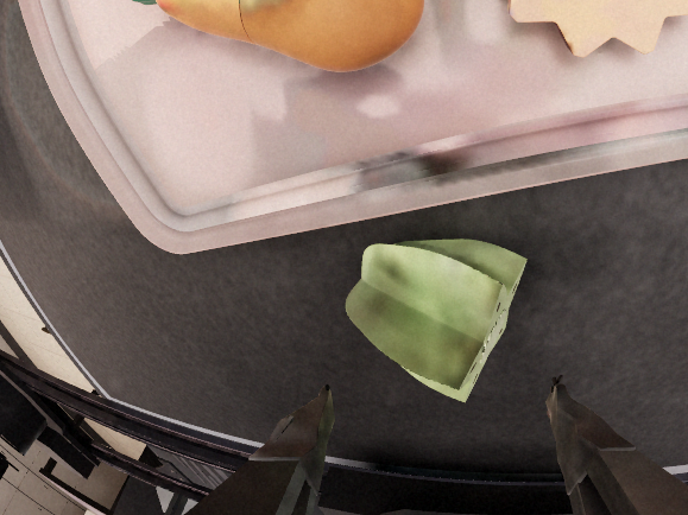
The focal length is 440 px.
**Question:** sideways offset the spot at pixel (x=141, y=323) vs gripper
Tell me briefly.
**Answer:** 153 millimeters to the left.

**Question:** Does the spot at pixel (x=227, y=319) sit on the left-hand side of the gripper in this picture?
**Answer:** Yes.

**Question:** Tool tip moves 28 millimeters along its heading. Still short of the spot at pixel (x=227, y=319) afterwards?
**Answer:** Yes.

